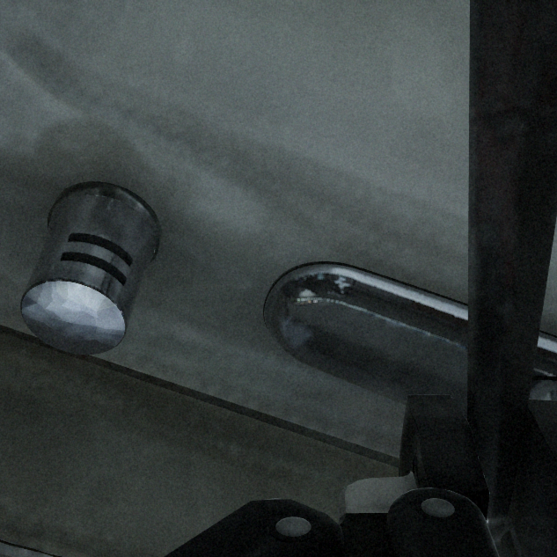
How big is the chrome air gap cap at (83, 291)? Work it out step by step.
Physical size ≈ 6.8 cm
Edges: (63, 351), (119, 185)
Apparent size = √((119 - 63)² + (351 - 185)²) = 175 px
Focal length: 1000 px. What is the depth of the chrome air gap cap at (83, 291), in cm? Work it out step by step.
Depth = focal length · physical size / apparent size = 1000 · 6.8 / 175 = 38.9 cm
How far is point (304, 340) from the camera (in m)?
0.425
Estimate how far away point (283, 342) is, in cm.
42.8
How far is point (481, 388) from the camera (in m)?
0.156
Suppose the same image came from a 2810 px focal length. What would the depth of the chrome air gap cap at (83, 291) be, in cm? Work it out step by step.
Depth = focal length · physical size / apparent size = 2810 · 6.8 / 175 = 109.2 cm
